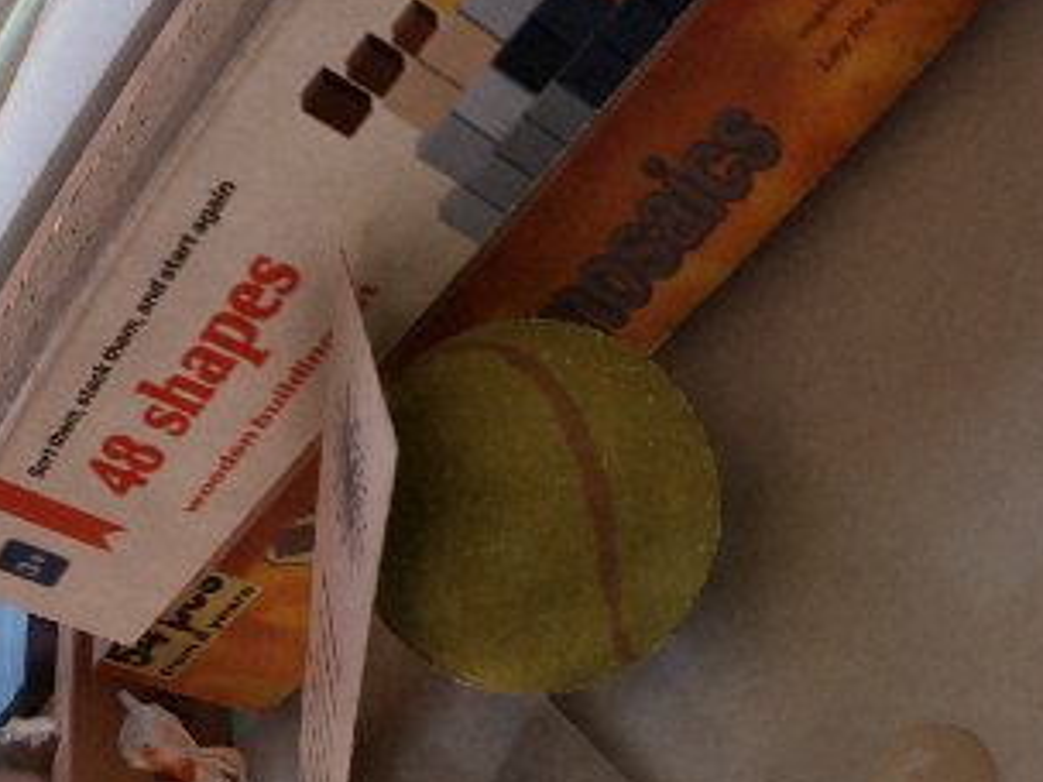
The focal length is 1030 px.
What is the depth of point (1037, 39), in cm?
15.0
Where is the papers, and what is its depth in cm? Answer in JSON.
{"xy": [190, 8], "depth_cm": 14.5}
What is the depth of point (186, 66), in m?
0.149
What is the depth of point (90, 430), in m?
0.182
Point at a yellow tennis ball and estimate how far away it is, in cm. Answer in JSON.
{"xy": [547, 461], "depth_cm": 14.1}
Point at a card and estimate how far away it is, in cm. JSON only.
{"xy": [348, 481], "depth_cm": 15.7}
